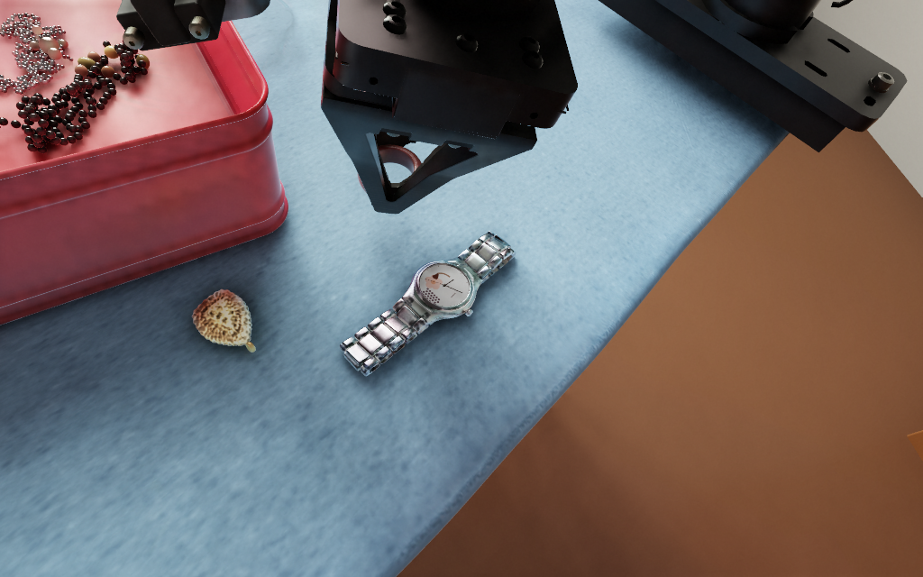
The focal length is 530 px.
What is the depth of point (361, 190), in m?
0.269
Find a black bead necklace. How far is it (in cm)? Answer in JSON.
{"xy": [31, 114], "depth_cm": 22.9}
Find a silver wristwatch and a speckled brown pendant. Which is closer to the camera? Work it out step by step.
Silver wristwatch: pixel (452, 289), depth ~ 24.0 cm
Speckled brown pendant: pixel (231, 325), depth ~ 21.4 cm
Comparison: 21.4 < 24.0
Closer to the camera: speckled brown pendant
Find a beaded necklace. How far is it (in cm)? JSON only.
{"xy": [46, 44], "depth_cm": 26.9}
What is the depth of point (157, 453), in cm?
19.2
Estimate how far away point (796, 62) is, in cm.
31.2
